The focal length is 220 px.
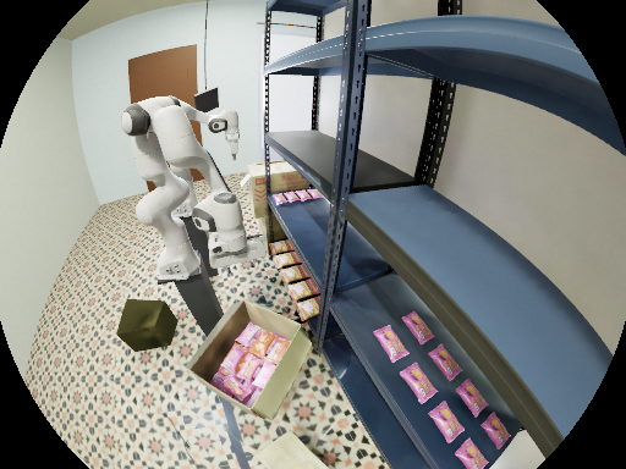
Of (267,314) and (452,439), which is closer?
(452,439)

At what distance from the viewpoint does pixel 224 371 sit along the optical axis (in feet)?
2.82

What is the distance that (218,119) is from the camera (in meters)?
1.03

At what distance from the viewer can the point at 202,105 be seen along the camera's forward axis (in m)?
1.45

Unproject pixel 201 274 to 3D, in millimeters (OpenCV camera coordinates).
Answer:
(-490, 174, 885)

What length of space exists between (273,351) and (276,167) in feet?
3.78

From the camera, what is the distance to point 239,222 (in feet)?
2.09

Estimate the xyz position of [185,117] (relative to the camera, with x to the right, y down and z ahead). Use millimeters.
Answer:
(-365, -334, 506)

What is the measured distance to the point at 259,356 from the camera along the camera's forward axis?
953mm

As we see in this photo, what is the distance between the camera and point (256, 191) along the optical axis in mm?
1465

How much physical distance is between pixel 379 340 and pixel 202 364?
741 mm

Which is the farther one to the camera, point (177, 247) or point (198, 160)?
point (177, 247)

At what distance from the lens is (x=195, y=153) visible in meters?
0.56

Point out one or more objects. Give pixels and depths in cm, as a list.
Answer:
- brown cardboard box [268,398]: 69.3 cm
- large brown carton [258,200]: 151.4 cm
- pink packet [248,364]: 89.2 cm
- dark olive cube [155,331]: 96.8 cm

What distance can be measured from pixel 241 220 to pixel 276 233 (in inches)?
43.08

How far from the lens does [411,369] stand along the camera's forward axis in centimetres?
56.7

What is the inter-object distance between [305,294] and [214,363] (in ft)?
2.16
